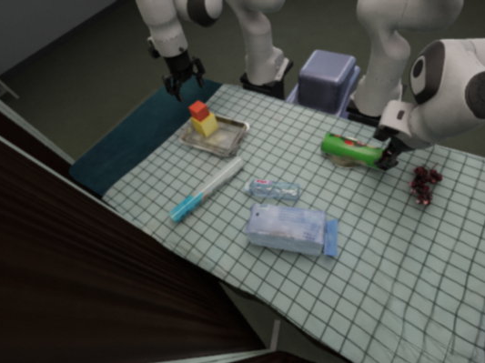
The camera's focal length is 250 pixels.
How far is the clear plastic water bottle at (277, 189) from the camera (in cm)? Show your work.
True size: about 15.7 cm
Edge pixels: (249, 186), (299, 192)
Apparent size = sqrt((299 - 249)^2 + (192 - 186)^2) = 50 px
Depth = focal length * true size / apparent size = 250 * 15.7 / 50 = 78.5 cm
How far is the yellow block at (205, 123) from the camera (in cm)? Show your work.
True size: about 9.3 cm
Edge pixels: (194, 128), (216, 120)
Apparent size = sqrt((216 - 194)^2 + (128 - 120)^2) = 23 px
Depth = focal length * true size / apparent size = 250 * 9.3 / 23 = 101.1 cm
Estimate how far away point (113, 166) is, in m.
0.986
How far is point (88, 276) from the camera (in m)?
0.247
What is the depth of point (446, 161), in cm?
80.8
